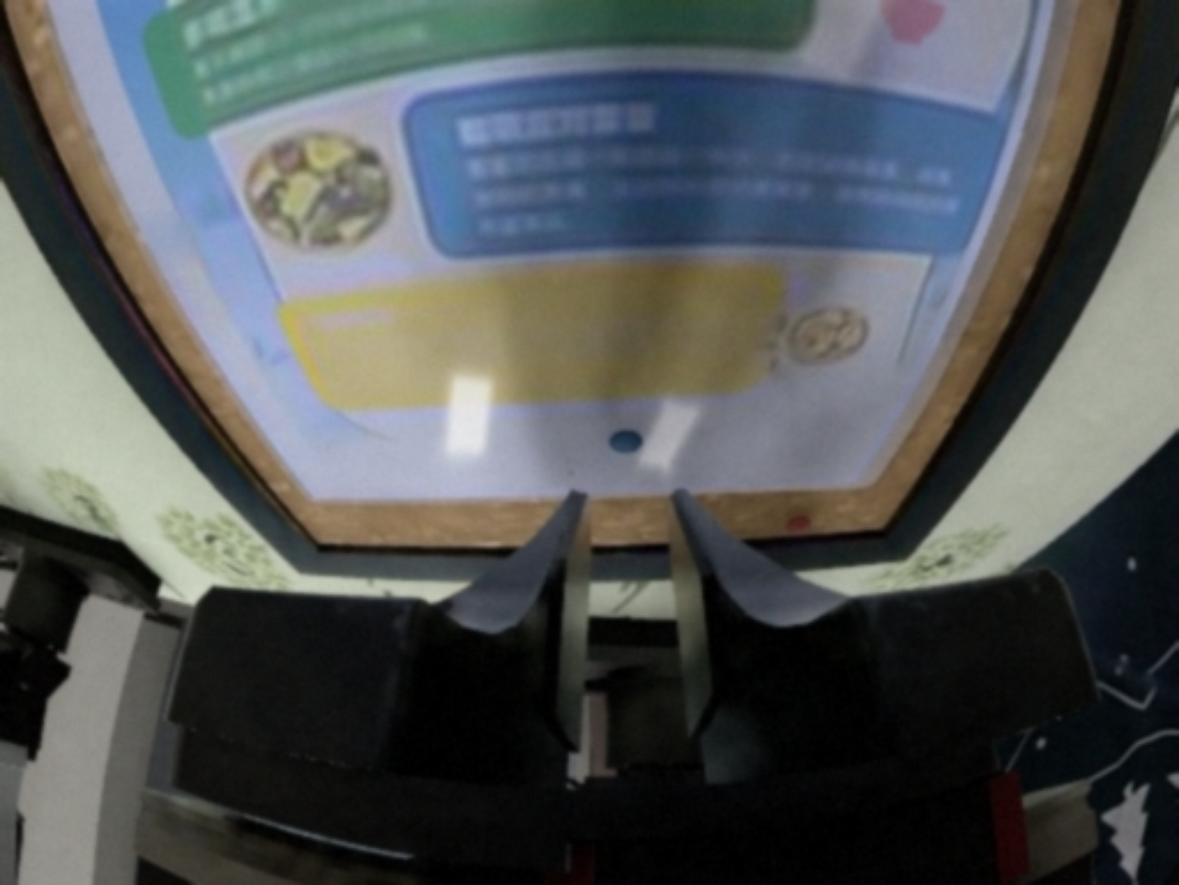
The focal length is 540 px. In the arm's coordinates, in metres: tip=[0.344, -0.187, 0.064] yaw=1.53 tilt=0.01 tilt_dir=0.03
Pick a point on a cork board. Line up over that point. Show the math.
Cork board: pixel (1041, 291)
Going straight down, the gripper lands at: (623, 427)
Offset right in the image ~ 0.114 m
Offset up in the image ~ 0.055 m
Image right, in the arm's axes = (cos(yaw), sin(yaw)) = (cos(1.53), sin(1.53)) = (0.041, 0.999)
Image up, in the arm's axes = (-sin(yaw), cos(yaw)) = (-0.999, 0.041)
Move = offset right * image right + offset up * image up = 0.114 * (0.041, 0.999) + 0.055 * (-0.999, 0.041) = (-0.050, 0.116) m
New position = tip + move = (0.344, -0.187) + (-0.050, 0.116) = (0.294, -0.071) m
Length of the move = sqrt((-0.050)**2 + 0.116**2) = 0.126 m
Lined up before moving (within 0.02 m)? 0.126 >= 0.02, so no
